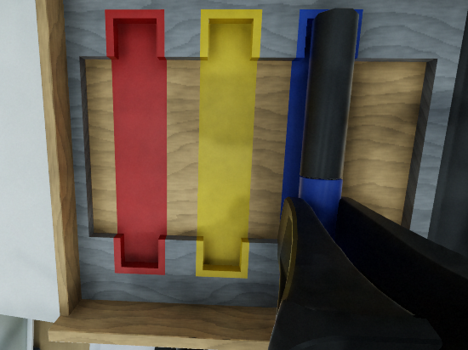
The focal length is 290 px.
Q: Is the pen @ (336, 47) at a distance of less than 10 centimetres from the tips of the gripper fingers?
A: yes
